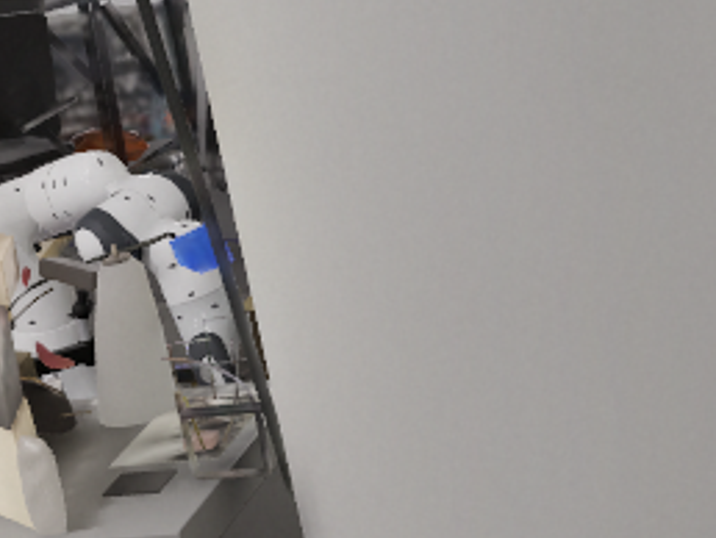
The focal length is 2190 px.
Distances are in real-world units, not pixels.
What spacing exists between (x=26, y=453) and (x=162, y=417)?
0.352 meters

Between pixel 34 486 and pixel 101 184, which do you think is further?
pixel 101 184

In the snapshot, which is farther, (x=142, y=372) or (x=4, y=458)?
(x=142, y=372)

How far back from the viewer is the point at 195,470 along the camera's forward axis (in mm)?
2442

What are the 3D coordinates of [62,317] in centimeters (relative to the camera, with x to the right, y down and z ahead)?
(-49.3, 8.1, 364.8)

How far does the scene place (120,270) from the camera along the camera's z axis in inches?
104.11

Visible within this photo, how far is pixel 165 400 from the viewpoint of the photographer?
2.689 meters

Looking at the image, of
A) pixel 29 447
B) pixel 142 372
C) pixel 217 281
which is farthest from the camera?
pixel 217 281

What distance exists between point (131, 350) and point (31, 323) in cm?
102.7

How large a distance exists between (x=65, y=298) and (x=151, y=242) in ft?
1.400

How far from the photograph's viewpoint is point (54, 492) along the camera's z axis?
235.7 cm

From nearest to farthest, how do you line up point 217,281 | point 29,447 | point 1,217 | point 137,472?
point 29,447 → point 137,472 → point 217,281 → point 1,217

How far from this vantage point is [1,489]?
2445 millimetres

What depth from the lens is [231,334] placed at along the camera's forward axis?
10.887 ft

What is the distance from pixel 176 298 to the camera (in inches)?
130.85

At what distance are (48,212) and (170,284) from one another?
281 millimetres

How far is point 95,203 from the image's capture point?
340.5 cm

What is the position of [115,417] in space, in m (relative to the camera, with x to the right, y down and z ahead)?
(-0.298, 0.182, 2.682)

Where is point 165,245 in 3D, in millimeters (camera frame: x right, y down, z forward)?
(-292, -36, 3311)

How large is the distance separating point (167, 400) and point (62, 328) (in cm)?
98.9

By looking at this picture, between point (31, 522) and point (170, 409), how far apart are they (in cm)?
33.6

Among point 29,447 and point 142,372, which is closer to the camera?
point 29,447

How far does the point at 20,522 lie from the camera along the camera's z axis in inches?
95.77
